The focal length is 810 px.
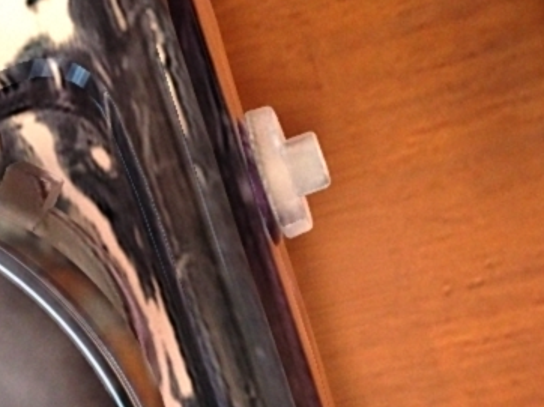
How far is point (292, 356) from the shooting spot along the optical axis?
0.154 m

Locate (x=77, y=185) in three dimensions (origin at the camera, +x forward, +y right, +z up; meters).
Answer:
(0.148, -0.036, 0.003)

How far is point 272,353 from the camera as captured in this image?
15.2cm

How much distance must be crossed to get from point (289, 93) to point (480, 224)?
51 millimetres

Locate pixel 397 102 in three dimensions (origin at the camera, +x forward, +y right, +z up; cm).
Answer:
(18.4, 2.7, 2.2)

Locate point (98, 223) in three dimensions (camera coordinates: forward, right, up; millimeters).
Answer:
(149, -32, -4)

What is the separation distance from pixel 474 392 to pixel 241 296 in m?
0.072

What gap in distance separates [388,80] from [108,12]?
0.069 m

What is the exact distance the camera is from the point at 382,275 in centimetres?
18.9

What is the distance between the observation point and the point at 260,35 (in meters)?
0.183

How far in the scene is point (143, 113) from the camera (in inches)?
5.57

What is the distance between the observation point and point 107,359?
9.3 centimetres

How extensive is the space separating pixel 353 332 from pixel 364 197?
3.2 centimetres

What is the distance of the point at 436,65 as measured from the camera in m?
0.182

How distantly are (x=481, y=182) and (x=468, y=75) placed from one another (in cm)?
2.3

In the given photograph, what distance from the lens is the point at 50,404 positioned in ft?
0.401

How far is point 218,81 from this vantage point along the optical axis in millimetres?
149
